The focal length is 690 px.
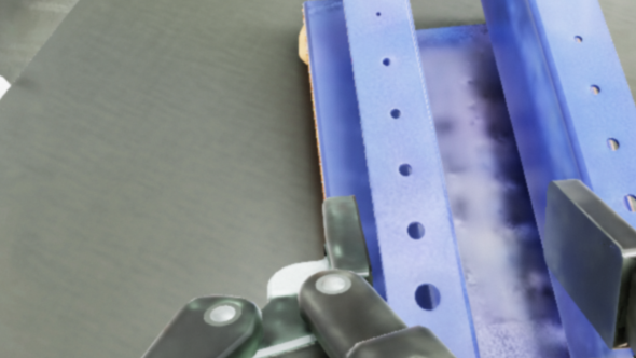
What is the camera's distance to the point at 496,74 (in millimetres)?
335

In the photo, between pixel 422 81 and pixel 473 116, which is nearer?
pixel 422 81

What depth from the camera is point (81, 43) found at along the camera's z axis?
353mm

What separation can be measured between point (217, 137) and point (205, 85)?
3.0 cm

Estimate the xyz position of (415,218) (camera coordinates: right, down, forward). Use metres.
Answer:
(0.031, 0.013, 0.220)

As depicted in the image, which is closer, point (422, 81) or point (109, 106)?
point (422, 81)

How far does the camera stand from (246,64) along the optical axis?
1.130 feet

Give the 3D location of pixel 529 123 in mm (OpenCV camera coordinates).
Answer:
(82, -21, 266)

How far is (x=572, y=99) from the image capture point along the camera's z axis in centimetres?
23.5

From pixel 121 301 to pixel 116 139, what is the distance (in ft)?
0.261

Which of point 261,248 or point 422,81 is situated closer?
point 422,81

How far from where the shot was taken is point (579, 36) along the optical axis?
24.7cm

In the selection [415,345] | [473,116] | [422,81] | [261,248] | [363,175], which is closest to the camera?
[415,345]

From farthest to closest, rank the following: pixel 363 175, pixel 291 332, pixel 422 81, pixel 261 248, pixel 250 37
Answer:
pixel 250 37
pixel 261 248
pixel 363 175
pixel 422 81
pixel 291 332

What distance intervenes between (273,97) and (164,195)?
2.78 inches

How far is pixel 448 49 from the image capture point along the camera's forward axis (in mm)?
342

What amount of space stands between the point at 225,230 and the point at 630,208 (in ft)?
0.550

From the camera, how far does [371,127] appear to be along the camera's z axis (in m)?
0.234

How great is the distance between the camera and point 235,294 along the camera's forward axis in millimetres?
293

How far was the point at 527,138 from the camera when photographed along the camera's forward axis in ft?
0.885

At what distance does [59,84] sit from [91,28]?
36 millimetres

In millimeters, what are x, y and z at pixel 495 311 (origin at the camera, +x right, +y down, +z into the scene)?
(74, 55, 285)
